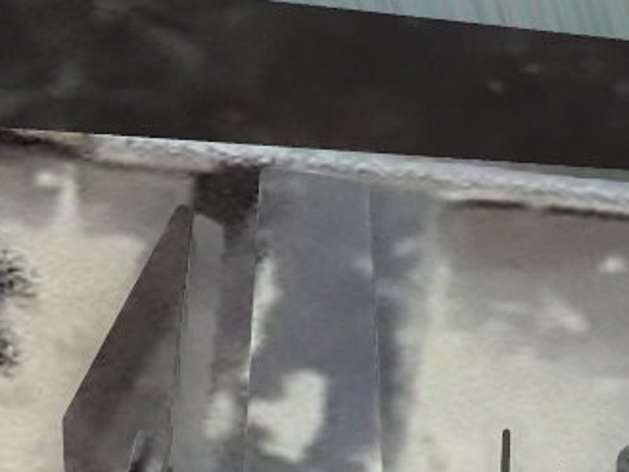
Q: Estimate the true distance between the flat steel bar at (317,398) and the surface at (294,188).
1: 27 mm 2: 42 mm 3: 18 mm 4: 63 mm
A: 4
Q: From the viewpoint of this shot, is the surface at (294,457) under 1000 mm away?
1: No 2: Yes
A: 2
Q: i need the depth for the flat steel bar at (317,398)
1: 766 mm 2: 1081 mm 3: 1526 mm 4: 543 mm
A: 1
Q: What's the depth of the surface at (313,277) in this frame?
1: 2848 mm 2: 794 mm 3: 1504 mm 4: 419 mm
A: 2
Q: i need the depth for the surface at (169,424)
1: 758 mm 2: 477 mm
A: 1
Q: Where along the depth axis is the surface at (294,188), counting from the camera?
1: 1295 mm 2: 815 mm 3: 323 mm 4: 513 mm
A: 2
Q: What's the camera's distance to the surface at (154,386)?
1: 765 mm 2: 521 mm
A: 1
